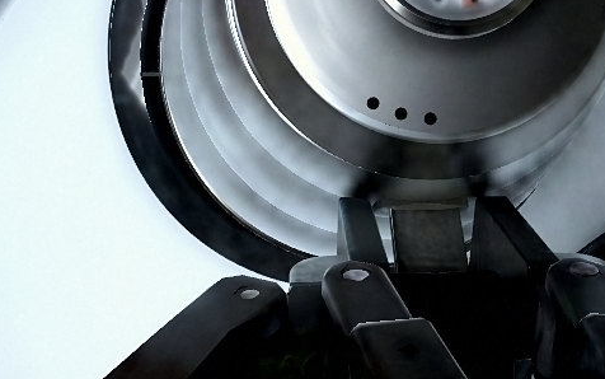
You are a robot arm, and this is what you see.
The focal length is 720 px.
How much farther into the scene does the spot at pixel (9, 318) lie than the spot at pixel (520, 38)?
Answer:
~0.167 m
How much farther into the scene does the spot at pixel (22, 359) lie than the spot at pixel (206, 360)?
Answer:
~0.214 m
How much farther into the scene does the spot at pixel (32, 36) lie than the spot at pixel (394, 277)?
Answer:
~0.135 m
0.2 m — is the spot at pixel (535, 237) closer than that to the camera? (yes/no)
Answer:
yes
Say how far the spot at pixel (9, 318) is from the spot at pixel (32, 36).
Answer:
~0.121 m
